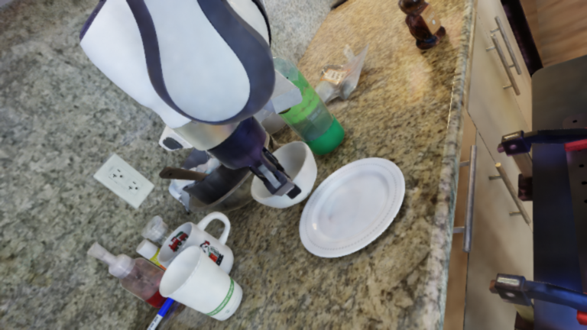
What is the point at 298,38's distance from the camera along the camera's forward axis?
1313mm

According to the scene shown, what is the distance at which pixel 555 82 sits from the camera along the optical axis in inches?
20.48

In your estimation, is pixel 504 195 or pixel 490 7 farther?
pixel 490 7

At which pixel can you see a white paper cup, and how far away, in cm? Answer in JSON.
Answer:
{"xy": [218, 300], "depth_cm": 53.8}

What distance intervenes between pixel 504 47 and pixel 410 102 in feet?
2.361

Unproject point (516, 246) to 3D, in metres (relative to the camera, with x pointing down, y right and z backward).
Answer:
(0.175, 0.480, -0.751)

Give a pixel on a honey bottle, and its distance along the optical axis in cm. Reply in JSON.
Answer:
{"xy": [420, 14], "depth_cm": 69.2}

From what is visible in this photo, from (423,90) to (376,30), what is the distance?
1.442ft

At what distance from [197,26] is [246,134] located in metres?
0.204

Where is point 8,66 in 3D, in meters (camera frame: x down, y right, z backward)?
(-0.183, -0.530, -0.648)

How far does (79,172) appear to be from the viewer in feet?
2.288

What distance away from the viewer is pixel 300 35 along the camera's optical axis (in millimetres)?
1327

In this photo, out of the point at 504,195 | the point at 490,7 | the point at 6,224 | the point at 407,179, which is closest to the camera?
the point at 407,179

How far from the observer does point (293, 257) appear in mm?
559

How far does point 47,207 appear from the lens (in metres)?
0.648

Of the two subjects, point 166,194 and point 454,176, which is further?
point 166,194

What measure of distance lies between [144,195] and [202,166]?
0.167 metres

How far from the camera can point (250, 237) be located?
68.1cm

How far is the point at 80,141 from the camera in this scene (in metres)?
0.710

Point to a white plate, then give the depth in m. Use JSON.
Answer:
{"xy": [357, 202], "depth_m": 0.542}

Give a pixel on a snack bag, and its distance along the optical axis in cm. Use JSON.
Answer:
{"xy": [338, 83], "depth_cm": 85.9}
